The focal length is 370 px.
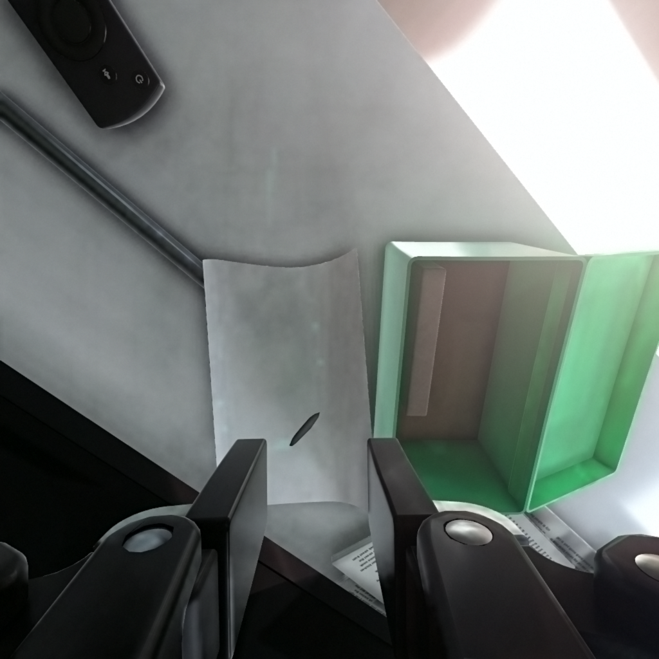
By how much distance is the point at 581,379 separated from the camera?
0.205 m

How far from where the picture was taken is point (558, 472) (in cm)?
22.6

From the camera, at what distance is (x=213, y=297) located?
8.13 inches

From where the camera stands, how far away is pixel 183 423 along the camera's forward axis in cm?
25.1

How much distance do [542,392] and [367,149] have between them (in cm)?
15.3

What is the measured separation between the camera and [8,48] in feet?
0.581

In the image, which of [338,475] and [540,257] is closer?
[540,257]

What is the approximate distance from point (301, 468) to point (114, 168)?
0.680ft

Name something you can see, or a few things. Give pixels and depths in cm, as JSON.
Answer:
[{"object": "black tv remote", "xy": [118, 76], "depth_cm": 16.7}, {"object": "curled white paper", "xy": [292, 324], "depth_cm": 21.5}]

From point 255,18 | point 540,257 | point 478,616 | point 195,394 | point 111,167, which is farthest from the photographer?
point 195,394

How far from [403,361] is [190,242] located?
0.137m

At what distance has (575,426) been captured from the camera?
21.8cm

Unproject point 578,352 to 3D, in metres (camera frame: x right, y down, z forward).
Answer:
(0.134, 0.013, 0.196)

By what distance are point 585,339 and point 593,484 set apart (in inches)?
5.93

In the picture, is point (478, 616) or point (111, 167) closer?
point (478, 616)

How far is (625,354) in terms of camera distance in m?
0.214

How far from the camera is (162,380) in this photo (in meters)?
0.240

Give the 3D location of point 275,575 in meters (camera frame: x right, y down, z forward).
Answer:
(-0.032, 0.147, 0.218)
